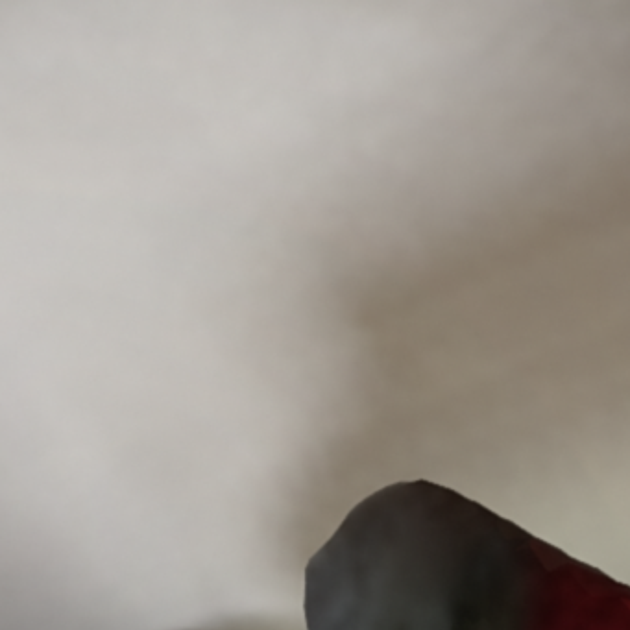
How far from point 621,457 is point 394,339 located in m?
0.115

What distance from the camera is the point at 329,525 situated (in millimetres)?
779

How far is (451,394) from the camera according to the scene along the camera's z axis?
0.726m

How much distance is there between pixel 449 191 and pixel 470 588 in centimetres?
31.0

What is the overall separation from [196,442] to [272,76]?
184mm

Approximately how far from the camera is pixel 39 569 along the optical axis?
2.634 feet

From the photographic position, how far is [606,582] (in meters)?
0.339

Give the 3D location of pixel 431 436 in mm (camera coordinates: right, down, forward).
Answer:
(48, 50, 742)

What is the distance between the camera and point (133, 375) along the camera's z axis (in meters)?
0.723

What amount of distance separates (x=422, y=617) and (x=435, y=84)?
0.284m

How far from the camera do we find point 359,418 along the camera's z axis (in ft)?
2.415

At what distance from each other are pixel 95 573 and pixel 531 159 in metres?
0.290

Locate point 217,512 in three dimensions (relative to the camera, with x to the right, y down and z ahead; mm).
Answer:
(-42, 85, 775)

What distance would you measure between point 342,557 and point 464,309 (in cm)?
29.5

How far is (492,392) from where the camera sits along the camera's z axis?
0.725 metres

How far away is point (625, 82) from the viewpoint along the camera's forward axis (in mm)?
627

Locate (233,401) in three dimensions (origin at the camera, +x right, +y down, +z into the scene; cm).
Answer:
(-3.3, 3.5, 73.1)

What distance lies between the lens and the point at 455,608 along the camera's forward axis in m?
0.373
